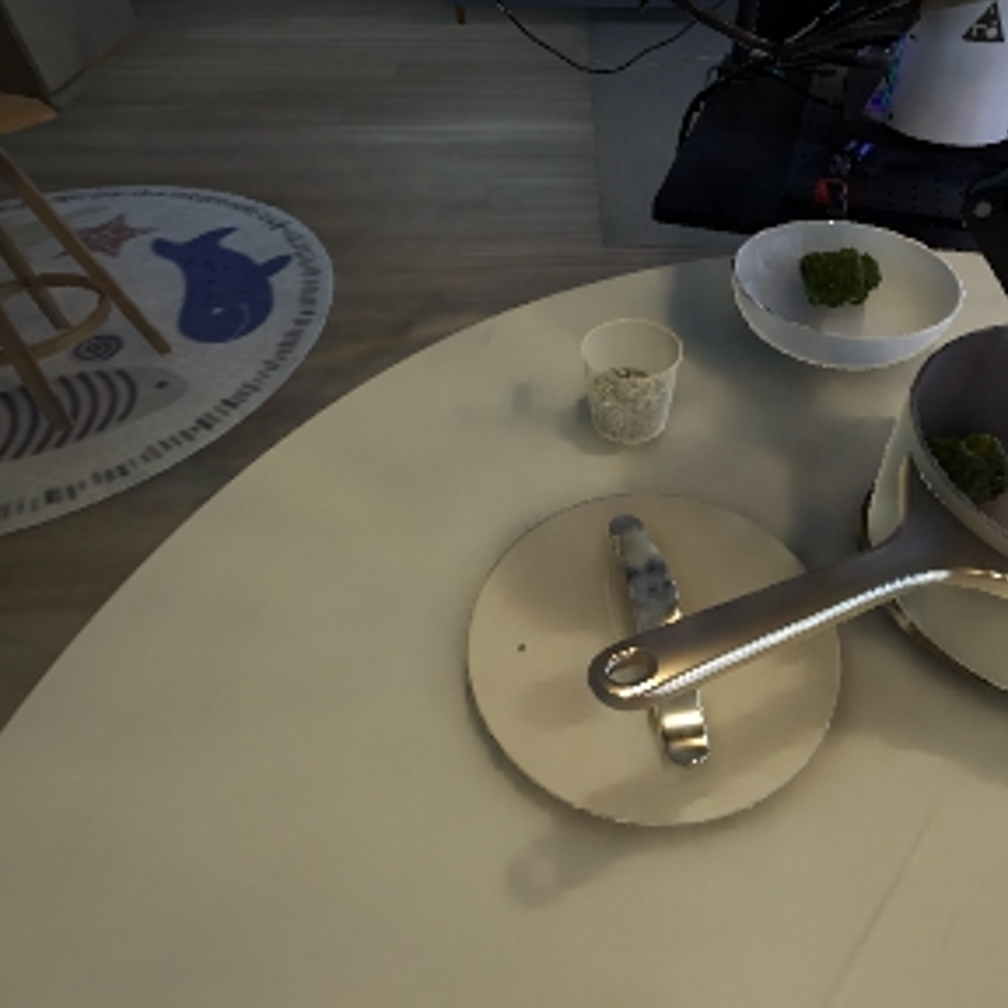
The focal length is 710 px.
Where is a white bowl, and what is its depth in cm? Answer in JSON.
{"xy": [834, 337], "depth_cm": 51.0}
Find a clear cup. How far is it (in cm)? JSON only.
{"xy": [649, 341], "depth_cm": 51.6}
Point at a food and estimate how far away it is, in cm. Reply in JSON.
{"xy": [820, 274], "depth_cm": 58.5}
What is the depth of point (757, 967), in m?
0.297
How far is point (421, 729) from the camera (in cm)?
36.6
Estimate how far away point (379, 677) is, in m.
0.386
